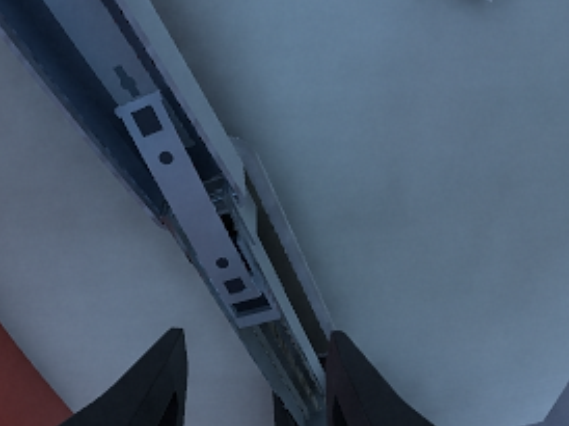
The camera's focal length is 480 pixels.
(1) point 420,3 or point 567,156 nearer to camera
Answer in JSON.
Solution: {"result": "point 420,3"}
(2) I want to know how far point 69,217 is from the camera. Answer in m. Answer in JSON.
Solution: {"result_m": 0.136}
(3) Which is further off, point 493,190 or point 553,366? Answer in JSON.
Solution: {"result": "point 553,366"}
